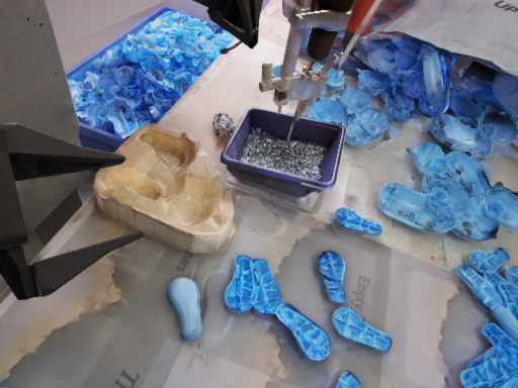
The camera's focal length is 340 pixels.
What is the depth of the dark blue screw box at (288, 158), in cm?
48.8
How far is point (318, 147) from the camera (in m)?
0.568
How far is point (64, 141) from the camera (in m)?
0.225
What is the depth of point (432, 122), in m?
0.695
